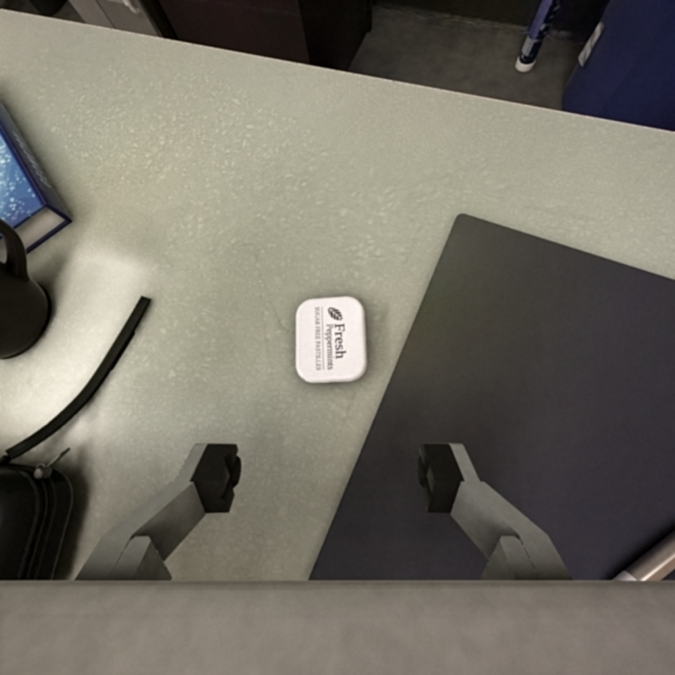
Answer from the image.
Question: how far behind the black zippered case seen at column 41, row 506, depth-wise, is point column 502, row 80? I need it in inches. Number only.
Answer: 37.9

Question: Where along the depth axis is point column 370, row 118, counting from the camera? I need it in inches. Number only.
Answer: 10.6

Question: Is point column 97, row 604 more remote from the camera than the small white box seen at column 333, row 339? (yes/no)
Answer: no

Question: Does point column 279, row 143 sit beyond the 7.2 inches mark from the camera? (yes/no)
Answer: yes

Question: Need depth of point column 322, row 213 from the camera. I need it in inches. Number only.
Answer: 10.0

